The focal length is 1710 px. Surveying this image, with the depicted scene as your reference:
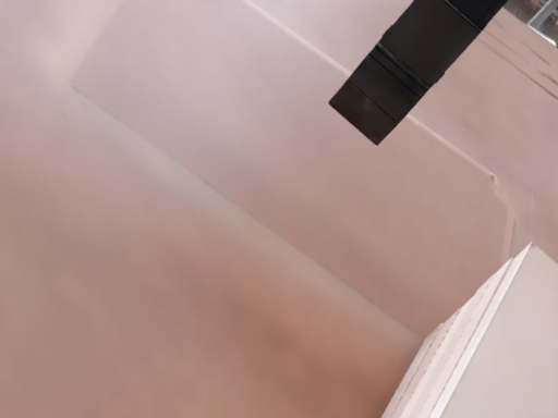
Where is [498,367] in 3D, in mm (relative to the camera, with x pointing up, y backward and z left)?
(-77, -831, -107)

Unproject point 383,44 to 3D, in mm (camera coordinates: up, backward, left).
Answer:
(62, -639, -39)

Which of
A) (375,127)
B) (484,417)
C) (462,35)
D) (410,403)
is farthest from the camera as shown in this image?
(410,403)

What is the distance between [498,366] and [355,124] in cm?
20.4

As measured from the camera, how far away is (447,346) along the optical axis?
90.3cm

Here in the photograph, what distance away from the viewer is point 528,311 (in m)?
0.887

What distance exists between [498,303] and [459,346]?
0.101 ft

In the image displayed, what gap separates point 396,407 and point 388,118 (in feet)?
0.901

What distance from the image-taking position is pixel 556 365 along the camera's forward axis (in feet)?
2.843

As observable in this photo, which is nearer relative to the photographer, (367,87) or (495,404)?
(367,87)

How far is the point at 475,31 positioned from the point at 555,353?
29.3 centimetres

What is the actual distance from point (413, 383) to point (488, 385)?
9.8 centimetres

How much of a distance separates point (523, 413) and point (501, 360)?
32mm

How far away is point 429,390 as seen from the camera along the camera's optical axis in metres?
0.844

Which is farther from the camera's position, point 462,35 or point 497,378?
point 497,378

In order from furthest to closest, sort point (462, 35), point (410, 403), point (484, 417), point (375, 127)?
point (410, 403) > point (484, 417) > point (375, 127) > point (462, 35)

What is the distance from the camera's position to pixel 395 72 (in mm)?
641

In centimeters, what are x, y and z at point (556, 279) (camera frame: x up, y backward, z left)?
(-3.8, -93.1, -15.1)

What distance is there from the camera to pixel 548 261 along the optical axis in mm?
939

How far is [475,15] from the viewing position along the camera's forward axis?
2.052 feet

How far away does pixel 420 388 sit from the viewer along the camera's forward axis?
87.9 cm

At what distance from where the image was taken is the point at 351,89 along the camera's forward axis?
661 mm

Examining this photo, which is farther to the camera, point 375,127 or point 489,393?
point 489,393
